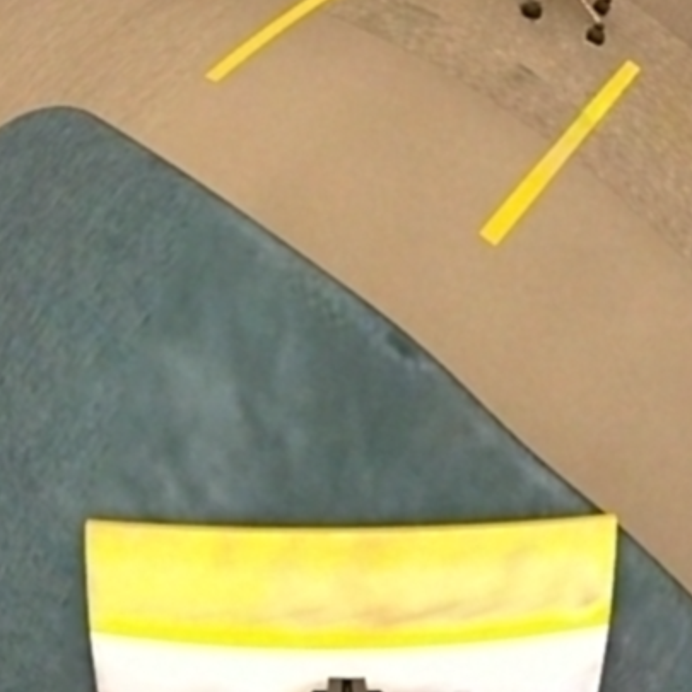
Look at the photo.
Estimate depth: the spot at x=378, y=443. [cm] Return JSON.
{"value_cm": 16.4}

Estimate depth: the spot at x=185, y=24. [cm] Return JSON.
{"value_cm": 109.6}

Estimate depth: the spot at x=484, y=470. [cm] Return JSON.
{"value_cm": 16.3}

